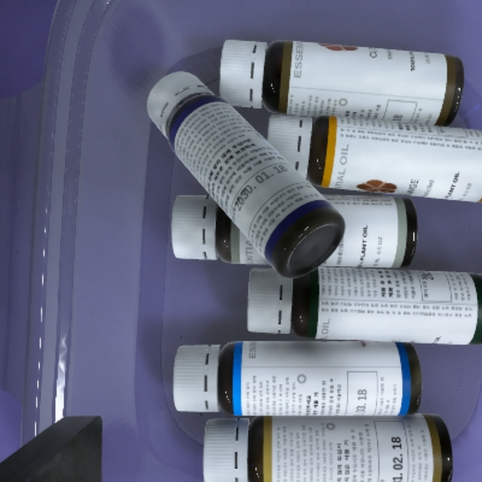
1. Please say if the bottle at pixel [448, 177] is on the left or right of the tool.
Right.
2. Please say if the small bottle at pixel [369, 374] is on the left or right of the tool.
Right.
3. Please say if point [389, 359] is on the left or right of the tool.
Right.
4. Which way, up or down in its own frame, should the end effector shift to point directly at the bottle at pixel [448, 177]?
Up.
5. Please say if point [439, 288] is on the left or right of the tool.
Right.
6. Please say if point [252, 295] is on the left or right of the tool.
Left.
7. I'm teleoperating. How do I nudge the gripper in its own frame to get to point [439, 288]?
Right by 4.5 cm / up by 3.4 cm / forward by 4.8 cm.
